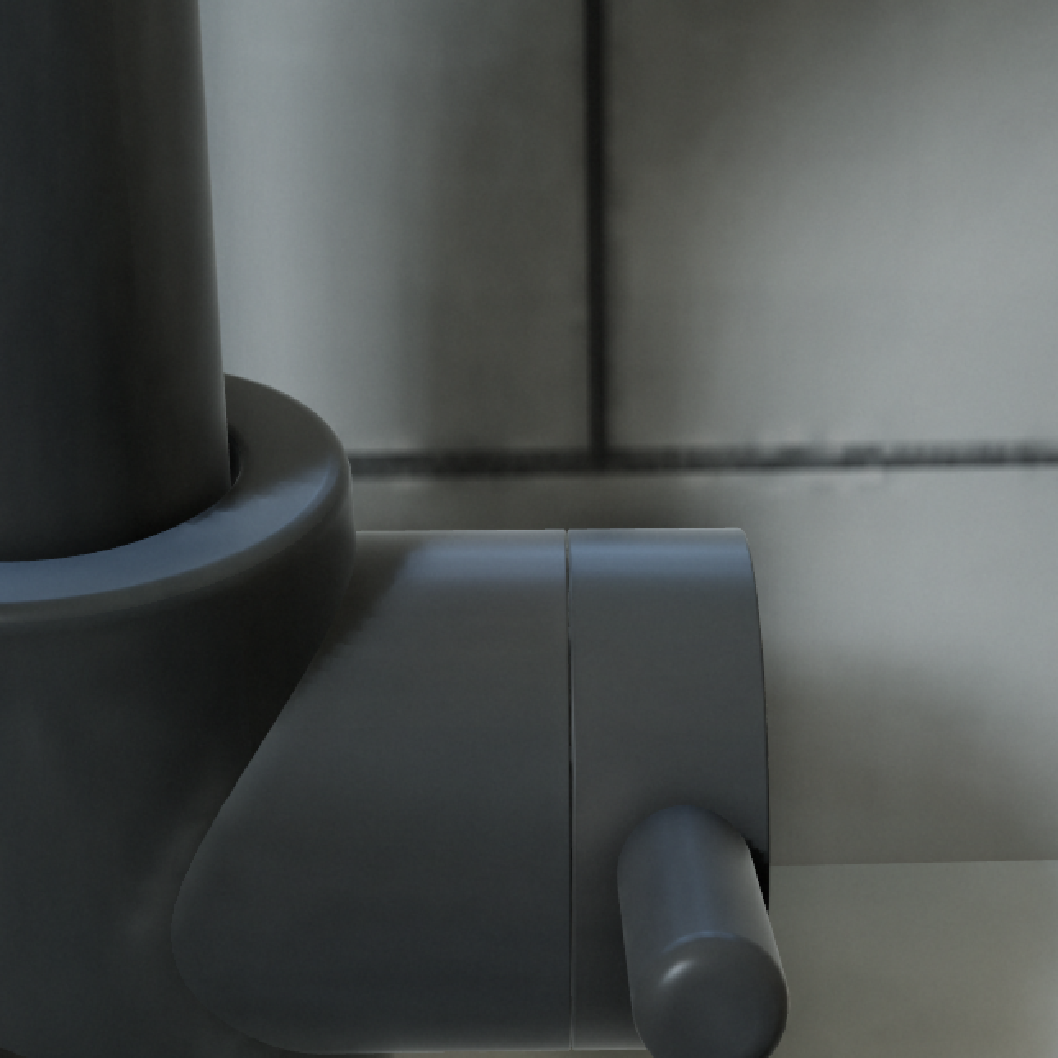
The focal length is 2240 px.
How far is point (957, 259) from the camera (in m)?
0.15
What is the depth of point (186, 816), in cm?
12.1
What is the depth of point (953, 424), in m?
0.16
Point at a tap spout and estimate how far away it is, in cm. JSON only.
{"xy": [9, 81], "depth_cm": 10.7}
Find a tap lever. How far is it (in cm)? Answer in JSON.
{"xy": [663, 899], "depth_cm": 11.0}
